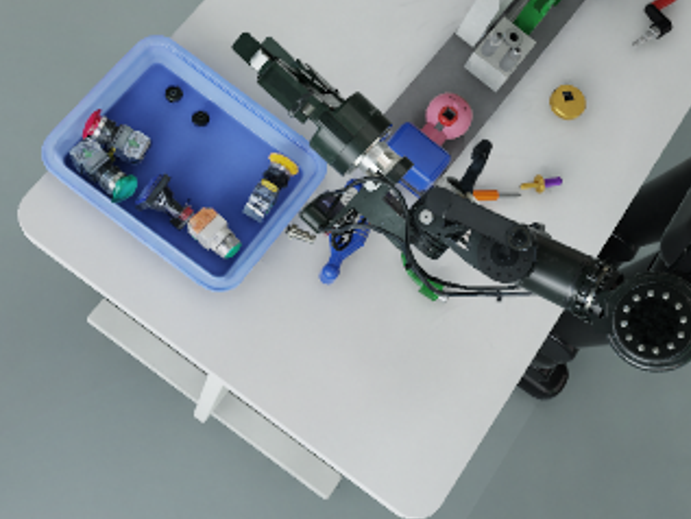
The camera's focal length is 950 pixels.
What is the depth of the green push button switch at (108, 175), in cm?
109.1
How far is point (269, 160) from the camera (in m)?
1.17
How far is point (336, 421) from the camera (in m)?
1.10
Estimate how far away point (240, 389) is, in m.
1.09
